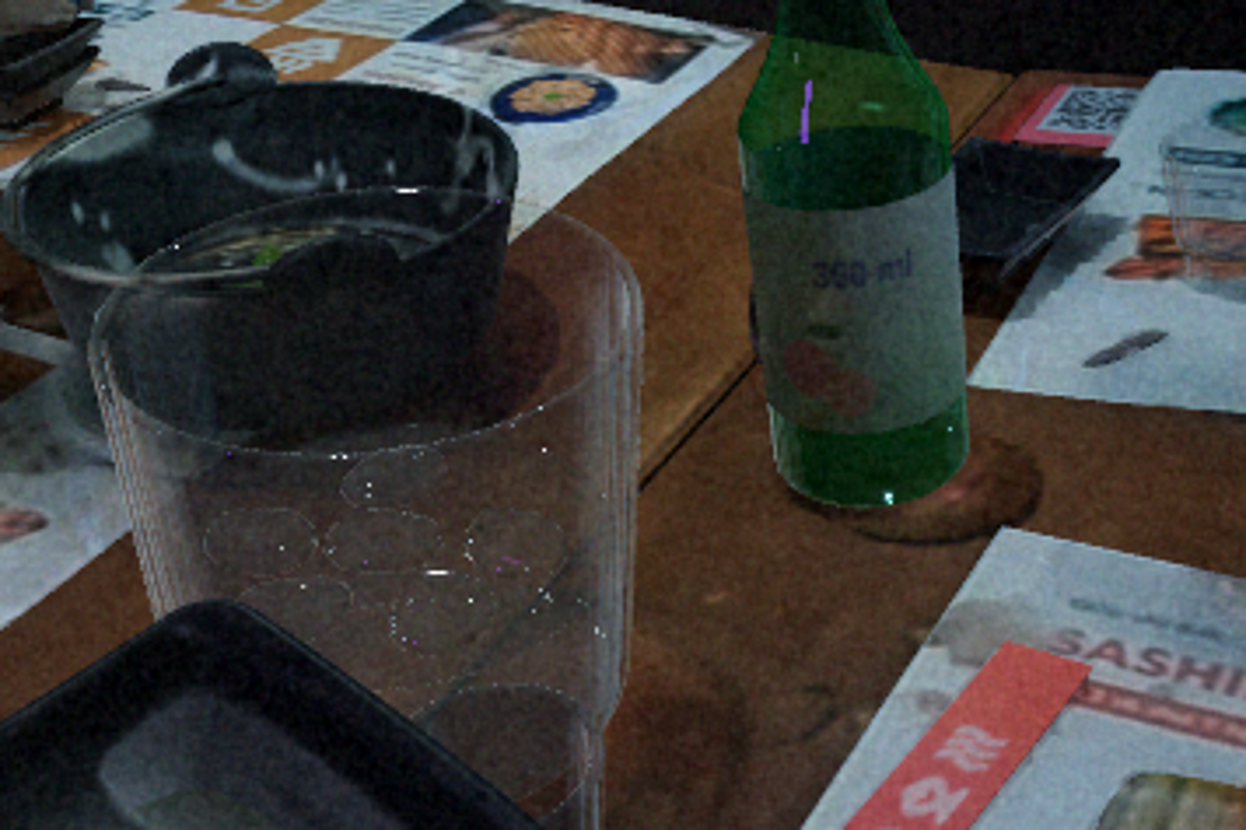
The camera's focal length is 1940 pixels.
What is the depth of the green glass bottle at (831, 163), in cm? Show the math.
Real size ~ 6.1 cm
Edge pixels: (742, 172), (951, 152)
Size in the image = sqrt((951 - 742)**2 + (172 - 152)**2) = 210 px
Distance from the camera = focal length * real size / size in the image = 1940 * 6.1 / 210 = 56.4 cm
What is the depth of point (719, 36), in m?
0.97
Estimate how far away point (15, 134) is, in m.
0.89
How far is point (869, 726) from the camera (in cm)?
50.7
